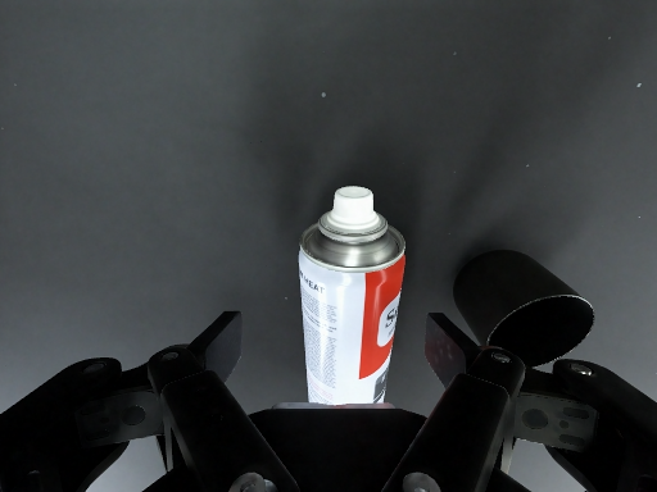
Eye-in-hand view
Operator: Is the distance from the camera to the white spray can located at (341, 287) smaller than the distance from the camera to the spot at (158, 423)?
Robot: No
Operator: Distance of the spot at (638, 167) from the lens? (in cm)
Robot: ~15.8 centimetres
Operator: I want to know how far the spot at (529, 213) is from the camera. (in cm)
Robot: ~16.8 centimetres
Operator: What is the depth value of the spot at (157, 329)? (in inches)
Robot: ~7.6 inches
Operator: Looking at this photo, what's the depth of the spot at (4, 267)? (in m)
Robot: ~0.162 metres
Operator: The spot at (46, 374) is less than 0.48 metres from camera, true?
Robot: Yes
